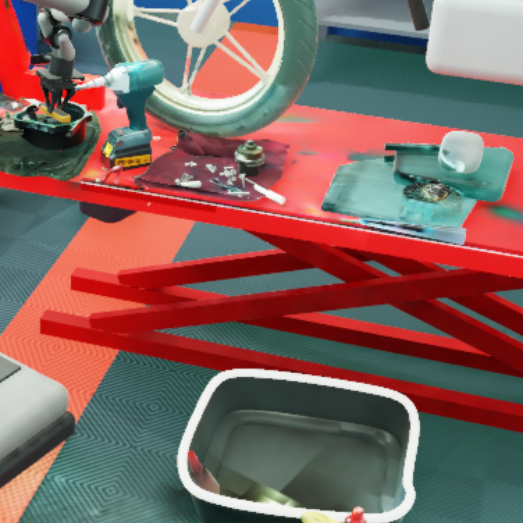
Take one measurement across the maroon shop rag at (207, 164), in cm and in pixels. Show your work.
Physical size ≈ 30.5 cm
Endpoints: (154, 159), (282, 173)
Size in pixels = √((282 - 154)² + (173 - 159)²) = 129 px
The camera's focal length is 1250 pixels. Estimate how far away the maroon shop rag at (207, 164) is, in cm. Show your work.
Depth = focal length × physical size / size in pixels = 1250 × 30.5 / 129 = 295.5 cm
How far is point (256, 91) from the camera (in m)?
2.985
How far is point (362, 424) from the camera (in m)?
3.116
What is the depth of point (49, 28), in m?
2.836
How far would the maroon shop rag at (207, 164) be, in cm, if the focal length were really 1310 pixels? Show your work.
Depth = focal length × physical size / size in pixels = 1310 × 30.5 / 129 = 309.7 cm
